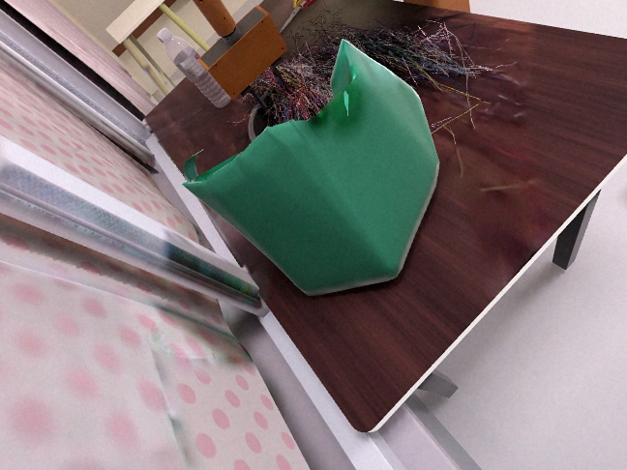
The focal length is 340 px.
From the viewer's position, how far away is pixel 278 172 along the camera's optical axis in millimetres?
368

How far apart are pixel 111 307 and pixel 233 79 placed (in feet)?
1.616

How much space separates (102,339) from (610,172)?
62.5cm

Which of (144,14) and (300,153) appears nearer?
(300,153)

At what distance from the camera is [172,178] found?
1.011m

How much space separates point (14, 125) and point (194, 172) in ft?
1.166

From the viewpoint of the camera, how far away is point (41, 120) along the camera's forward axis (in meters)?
0.675

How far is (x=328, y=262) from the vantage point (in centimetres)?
47.6

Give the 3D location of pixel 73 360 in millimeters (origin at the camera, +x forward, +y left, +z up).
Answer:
(291, 195, -101)

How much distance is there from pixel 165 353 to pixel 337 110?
0.324m

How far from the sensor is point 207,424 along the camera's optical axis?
0.355 metres

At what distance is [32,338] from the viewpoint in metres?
0.278

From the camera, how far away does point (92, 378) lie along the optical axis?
0.291 metres

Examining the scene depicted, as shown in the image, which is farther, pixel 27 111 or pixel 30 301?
pixel 27 111

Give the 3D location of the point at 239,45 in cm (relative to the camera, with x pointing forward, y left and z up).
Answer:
(63.2, 13.8, 35.9)

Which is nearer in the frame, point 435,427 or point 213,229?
point 213,229

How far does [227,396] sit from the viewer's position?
1.379 ft
